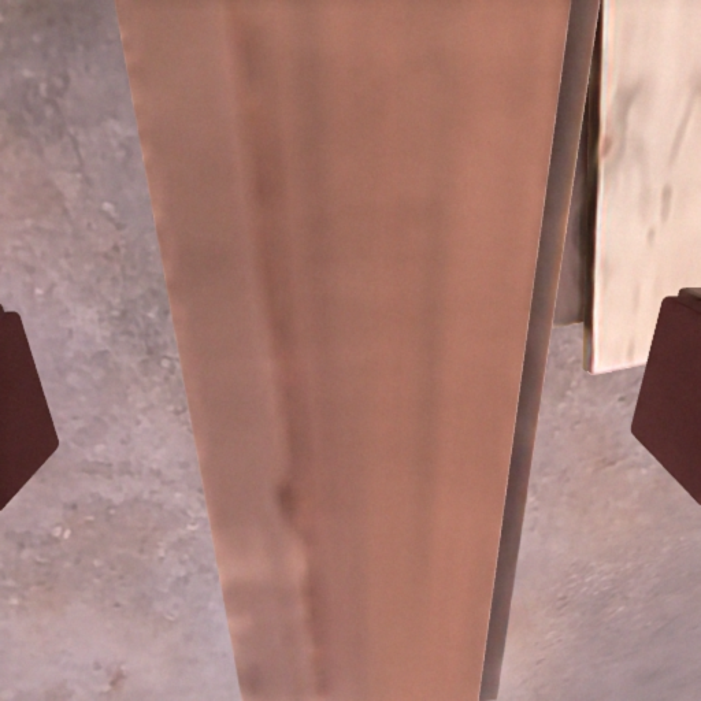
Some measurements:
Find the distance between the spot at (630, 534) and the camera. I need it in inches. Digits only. 48.5
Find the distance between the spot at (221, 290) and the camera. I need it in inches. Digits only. 3.7
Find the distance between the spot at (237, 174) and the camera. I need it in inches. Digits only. 3.4
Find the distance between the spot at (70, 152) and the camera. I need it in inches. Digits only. 29.6
